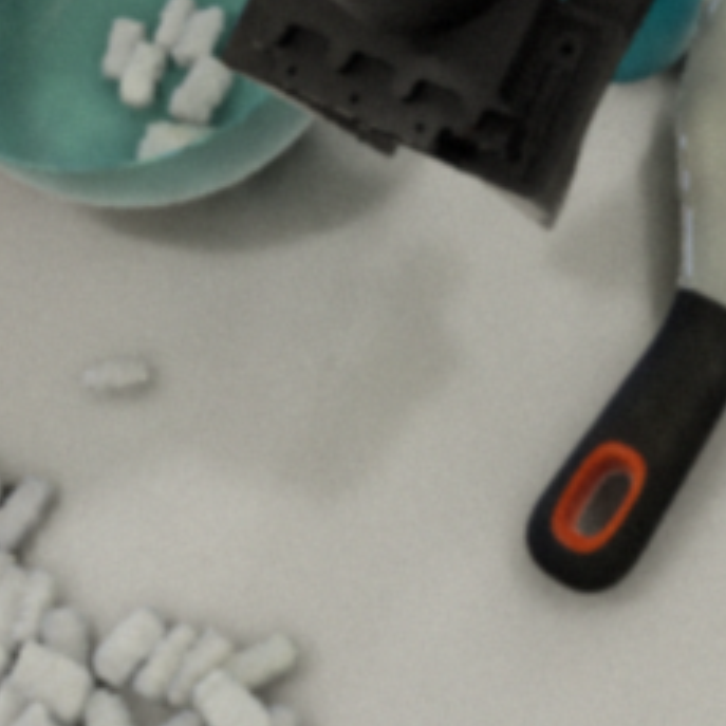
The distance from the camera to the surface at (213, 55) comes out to twenty-six inches.
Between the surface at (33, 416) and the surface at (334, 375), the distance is four inches.
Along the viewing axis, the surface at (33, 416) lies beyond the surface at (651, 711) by three inches.
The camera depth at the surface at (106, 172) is twenty-two inches.
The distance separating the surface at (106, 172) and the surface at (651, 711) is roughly ten inches.
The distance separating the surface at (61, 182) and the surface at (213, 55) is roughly four inches.
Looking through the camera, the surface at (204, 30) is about twenty-six inches away.
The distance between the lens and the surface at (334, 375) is twenty-four inches.
